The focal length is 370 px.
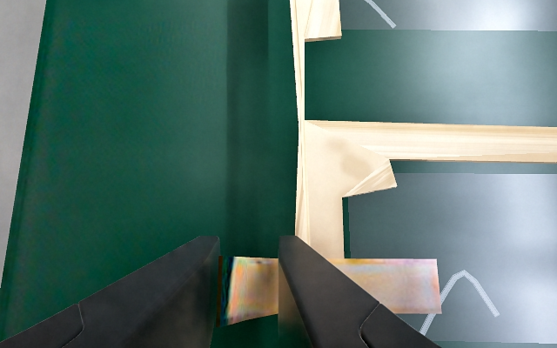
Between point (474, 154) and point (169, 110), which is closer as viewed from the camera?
point (474, 154)

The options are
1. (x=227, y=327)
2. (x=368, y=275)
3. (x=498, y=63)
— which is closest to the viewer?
(x=368, y=275)

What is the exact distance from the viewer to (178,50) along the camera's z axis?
135mm

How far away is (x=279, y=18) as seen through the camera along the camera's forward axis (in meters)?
0.139

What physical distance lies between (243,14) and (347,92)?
0.161 ft

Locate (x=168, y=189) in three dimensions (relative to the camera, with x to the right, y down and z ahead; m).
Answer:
(-0.036, 0.005, 0.122)

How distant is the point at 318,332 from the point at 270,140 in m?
0.091

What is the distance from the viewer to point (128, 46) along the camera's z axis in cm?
13.5

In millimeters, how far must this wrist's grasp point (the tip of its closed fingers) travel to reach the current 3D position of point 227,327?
41

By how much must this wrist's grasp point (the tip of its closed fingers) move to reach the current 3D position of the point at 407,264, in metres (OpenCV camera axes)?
(0.038, 0.002, 0.004)

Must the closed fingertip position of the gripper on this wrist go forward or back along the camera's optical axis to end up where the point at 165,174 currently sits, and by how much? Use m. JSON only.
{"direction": "forward", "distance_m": 0.041}

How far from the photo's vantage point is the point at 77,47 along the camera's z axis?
13.5 cm

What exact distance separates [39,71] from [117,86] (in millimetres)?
29

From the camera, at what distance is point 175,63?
0.134m

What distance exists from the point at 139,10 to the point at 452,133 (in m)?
0.117

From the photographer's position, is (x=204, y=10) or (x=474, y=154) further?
(x=204, y=10)

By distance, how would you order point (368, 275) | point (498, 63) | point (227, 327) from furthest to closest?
point (498, 63) > point (227, 327) > point (368, 275)

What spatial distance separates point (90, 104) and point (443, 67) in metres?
0.126

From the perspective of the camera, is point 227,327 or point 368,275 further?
point 227,327

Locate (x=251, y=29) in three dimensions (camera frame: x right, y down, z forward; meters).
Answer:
(-0.010, -0.053, 0.137)

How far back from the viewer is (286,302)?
0.057m

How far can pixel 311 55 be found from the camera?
135 millimetres

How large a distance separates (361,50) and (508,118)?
0.185ft

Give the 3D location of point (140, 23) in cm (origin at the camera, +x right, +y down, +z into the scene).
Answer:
(-5.1, -5.5, 13.7)

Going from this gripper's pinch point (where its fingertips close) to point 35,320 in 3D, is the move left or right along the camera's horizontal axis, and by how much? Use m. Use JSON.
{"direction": "left", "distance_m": 0.065}

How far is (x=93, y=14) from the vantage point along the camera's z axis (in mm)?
138

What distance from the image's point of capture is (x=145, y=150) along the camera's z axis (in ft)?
0.412
